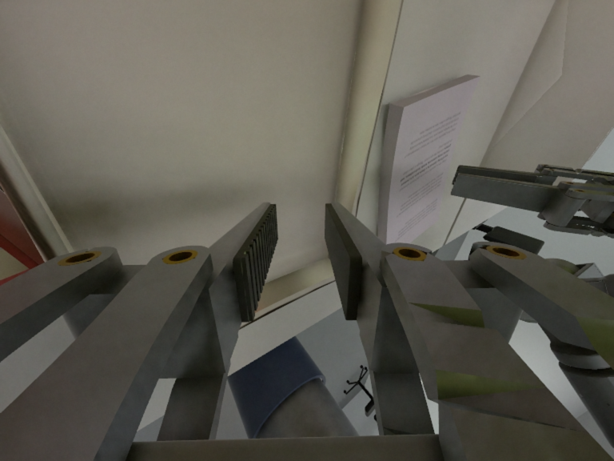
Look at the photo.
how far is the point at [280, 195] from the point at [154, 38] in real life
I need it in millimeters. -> It's about 149 mm.
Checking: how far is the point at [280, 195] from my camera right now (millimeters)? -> I'd say 235 mm.
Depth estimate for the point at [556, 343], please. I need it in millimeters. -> 375 mm, roughly.
